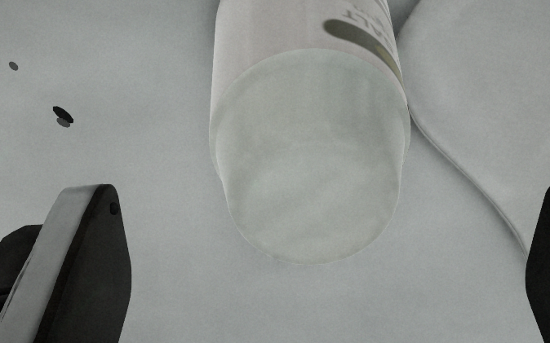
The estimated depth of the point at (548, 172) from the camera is 18.3 cm.
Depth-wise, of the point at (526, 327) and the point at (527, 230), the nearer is the point at (527, 230).
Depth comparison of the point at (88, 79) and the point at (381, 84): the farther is the point at (88, 79).
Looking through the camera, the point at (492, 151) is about 17.8 cm away.
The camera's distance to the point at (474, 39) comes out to 15.9 cm.
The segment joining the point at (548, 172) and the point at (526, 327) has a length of 7.1 cm.
